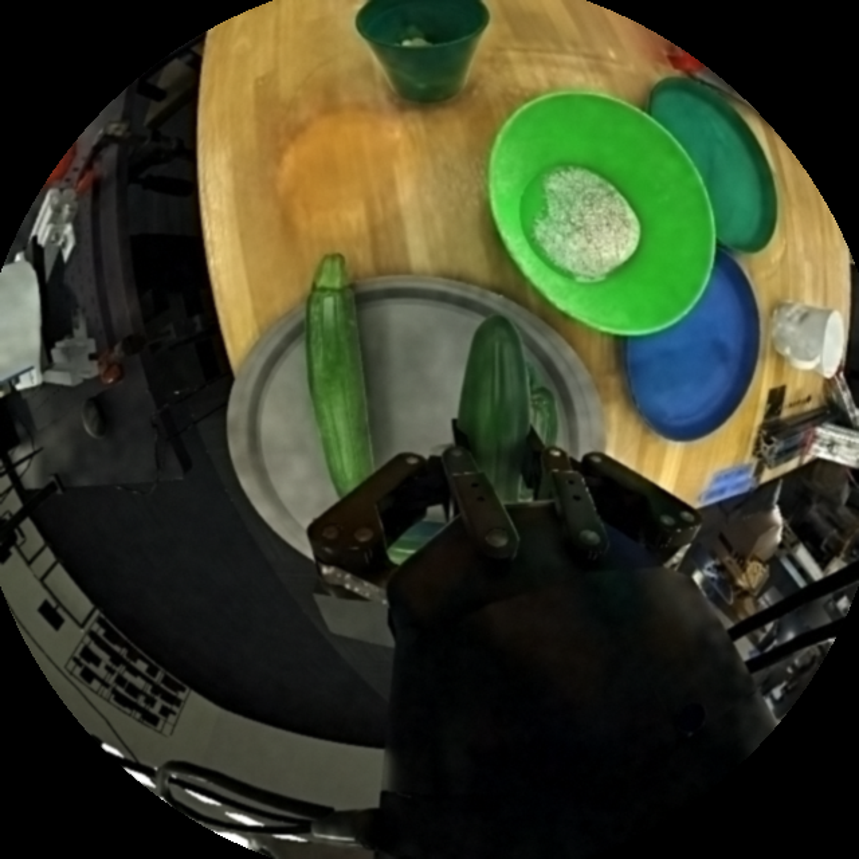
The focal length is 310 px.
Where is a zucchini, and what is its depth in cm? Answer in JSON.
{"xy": [326, 320], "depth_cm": 18.3}
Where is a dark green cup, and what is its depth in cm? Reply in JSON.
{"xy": [423, 73], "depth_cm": 10.1}
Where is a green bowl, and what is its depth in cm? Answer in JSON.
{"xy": [674, 289], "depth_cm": 15.3}
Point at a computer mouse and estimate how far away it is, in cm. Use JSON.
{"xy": [89, 418], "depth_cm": 22.6}
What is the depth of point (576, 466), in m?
0.127
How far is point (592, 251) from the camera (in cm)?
18.3
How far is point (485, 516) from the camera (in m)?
0.085
